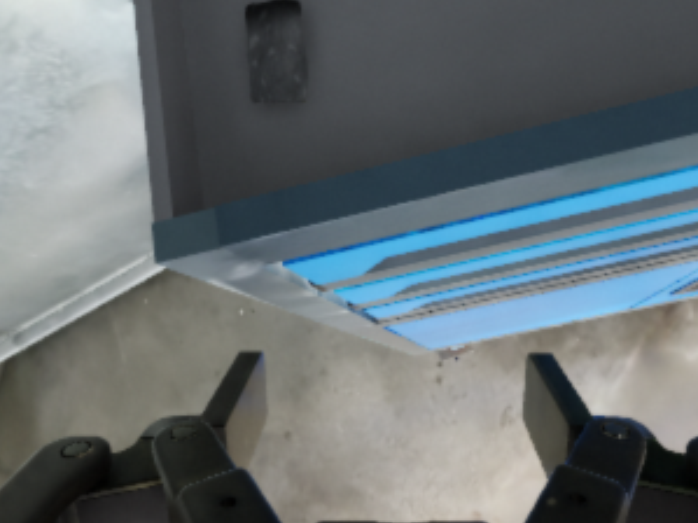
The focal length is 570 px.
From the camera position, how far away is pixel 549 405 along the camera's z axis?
134 mm

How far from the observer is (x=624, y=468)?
0.10m

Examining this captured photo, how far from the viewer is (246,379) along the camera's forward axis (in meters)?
0.14

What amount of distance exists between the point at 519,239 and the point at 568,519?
27.9 cm

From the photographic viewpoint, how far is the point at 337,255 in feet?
1.02

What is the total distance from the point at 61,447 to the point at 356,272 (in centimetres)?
24.9

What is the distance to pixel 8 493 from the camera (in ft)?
0.34

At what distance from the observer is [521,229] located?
342 mm

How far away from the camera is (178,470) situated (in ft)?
0.35

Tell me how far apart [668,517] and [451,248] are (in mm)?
252

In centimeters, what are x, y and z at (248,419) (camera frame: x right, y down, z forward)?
(-2.4, 3.9, 14.5)

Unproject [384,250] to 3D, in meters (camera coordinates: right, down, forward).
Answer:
(0.022, -0.005, 0.318)

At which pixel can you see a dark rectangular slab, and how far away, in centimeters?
(288, 61), 31.0 centimeters

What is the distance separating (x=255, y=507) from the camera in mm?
91
